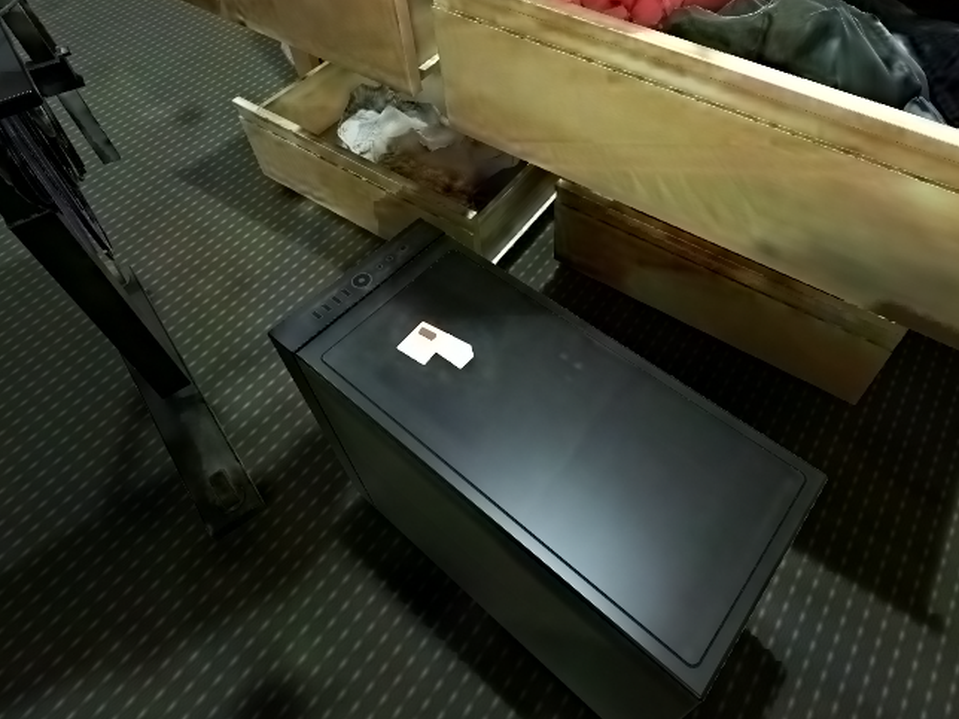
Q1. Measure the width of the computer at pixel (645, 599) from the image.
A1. 21.2 in

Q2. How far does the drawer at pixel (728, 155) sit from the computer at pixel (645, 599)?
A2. 15.5 in

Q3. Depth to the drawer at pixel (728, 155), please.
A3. 24.1 in

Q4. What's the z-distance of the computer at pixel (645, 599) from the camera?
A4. 21.5 in

